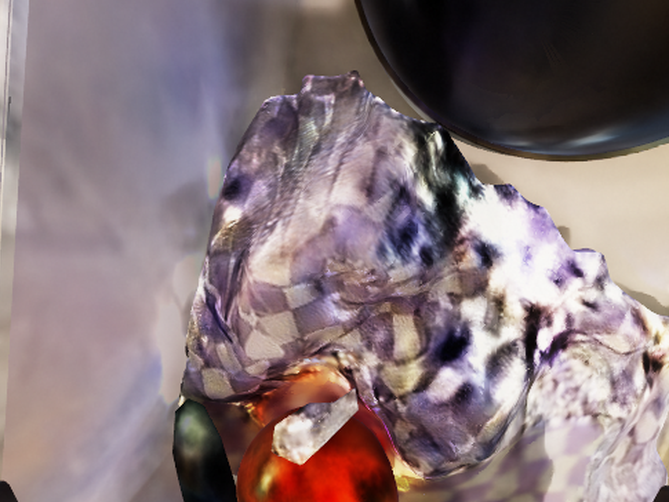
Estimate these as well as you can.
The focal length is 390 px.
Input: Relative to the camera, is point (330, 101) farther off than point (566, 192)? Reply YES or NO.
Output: NO
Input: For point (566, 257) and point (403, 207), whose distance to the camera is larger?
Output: point (566, 257)
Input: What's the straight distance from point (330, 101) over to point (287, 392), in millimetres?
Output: 140mm
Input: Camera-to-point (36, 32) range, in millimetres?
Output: 95mm
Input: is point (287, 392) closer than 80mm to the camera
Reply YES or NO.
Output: NO
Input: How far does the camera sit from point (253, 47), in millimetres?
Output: 193mm
